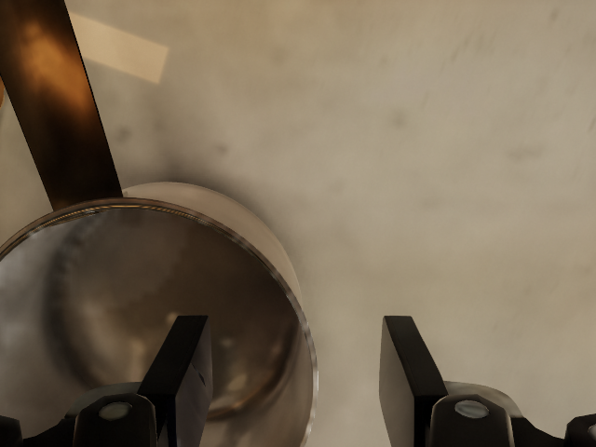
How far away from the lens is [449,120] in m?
0.163

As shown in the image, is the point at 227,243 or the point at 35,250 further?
the point at 227,243

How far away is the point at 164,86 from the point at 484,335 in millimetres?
120

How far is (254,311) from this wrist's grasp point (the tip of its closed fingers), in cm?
4.2

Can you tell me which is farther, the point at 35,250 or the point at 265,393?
the point at 265,393

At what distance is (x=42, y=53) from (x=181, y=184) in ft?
0.170

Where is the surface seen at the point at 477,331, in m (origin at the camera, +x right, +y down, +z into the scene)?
(0.055, 0.033, 0.179)

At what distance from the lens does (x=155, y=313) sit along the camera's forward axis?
178 mm

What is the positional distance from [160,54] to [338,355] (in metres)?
0.103

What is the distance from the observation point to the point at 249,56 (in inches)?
6.28

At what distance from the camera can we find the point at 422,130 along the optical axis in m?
0.164

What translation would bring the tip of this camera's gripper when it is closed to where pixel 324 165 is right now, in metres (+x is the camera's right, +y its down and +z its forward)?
(0.008, -0.047, 0.029)

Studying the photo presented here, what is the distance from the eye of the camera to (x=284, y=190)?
169 mm

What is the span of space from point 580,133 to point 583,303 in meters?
0.051

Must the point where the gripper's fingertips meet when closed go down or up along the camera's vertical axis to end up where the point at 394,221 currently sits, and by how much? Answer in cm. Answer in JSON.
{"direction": "up", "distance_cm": 3.1}

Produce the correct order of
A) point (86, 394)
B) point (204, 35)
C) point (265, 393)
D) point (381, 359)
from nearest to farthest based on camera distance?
point (86, 394)
point (381, 359)
point (204, 35)
point (265, 393)

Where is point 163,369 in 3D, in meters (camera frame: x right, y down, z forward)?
(-0.025, 0.027, 0.108)

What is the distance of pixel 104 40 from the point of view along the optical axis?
159mm

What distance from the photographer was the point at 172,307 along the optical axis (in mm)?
177

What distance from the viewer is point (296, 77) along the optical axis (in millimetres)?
161

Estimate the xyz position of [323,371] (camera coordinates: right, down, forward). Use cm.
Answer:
(0.8, 4.6, 18.3)

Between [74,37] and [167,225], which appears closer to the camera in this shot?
[74,37]

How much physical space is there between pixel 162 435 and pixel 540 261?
0.124 m

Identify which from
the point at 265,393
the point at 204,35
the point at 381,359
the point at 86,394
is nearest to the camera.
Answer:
the point at 86,394

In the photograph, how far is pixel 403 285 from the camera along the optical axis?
0.175 metres

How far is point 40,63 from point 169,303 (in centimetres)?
8.2

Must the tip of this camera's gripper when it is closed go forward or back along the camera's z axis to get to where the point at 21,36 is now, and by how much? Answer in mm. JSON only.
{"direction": "back", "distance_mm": 20}
